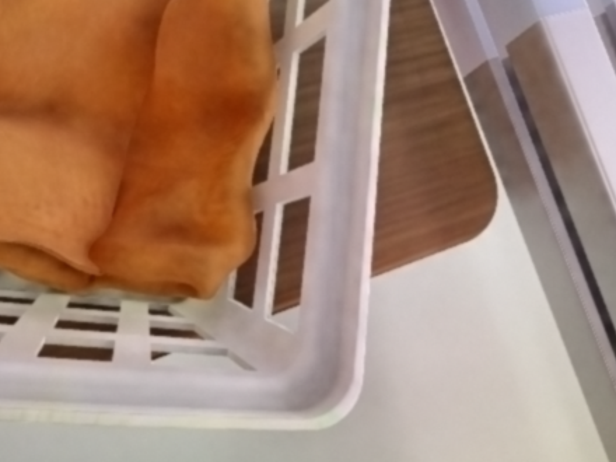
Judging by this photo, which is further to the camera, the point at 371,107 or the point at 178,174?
the point at 178,174

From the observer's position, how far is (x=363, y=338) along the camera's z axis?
0.319ft

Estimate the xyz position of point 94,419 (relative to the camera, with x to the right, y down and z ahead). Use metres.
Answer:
(-0.027, 0.024, 0.087)

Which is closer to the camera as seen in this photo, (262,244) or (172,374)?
(172,374)

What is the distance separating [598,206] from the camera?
0.151 metres

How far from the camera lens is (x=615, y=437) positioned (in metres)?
0.173

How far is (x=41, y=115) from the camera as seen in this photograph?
0.448 ft

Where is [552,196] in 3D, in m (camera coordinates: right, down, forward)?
(0.065, -0.009, 0.170)

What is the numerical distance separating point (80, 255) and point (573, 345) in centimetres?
13.0

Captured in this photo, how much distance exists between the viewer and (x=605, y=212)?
14.9 centimetres

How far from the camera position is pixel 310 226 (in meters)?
0.111

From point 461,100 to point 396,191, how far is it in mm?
35

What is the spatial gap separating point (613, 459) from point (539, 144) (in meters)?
0.089

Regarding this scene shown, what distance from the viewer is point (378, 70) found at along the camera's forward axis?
0.342ft

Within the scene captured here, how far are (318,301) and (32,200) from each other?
5.6cm

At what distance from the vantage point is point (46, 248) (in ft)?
0.382

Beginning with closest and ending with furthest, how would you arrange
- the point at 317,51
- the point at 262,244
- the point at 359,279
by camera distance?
the point at 359,279
the point at 262,244
the point at 317,51

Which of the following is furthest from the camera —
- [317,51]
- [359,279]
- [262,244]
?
[317,51]

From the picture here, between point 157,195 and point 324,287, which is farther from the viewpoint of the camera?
point 157,195

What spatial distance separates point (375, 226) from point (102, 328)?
0.232 ft

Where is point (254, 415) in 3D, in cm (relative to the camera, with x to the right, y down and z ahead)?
(-0.8, 2.6, 9.4)

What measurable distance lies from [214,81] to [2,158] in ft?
0.141

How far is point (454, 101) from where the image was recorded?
0.597 feet
